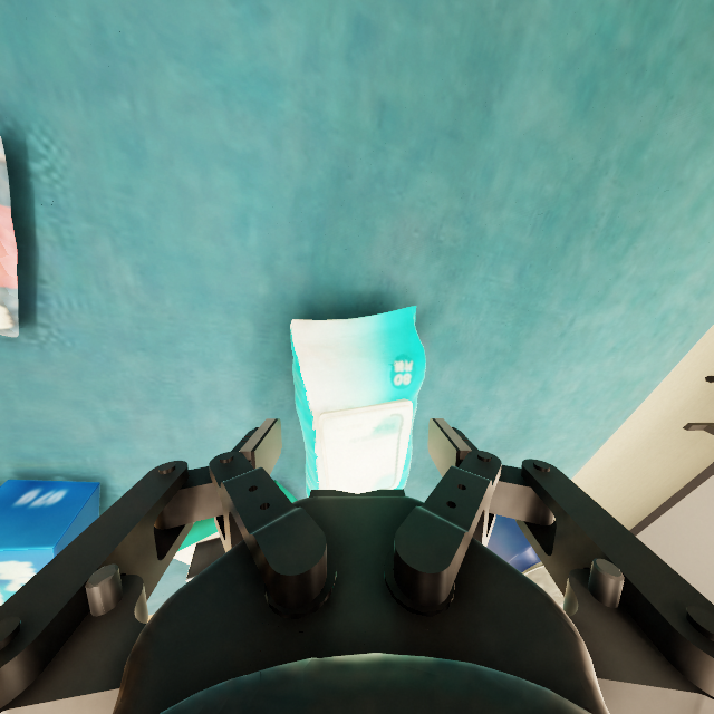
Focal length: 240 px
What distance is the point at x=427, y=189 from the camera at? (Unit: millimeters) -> Maybe 157 millimeters.
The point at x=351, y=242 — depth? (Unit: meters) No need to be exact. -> It's about 0.16 meters away.
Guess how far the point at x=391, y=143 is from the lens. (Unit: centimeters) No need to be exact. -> The point at x=391, y=143 sits about 14 centimeters away.
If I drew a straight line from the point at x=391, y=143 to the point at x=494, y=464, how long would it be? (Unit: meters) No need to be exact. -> It's about 0.17 meters.
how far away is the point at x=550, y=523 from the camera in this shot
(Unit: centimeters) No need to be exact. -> It's 9 centimeters away.
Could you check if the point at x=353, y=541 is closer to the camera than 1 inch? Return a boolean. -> false
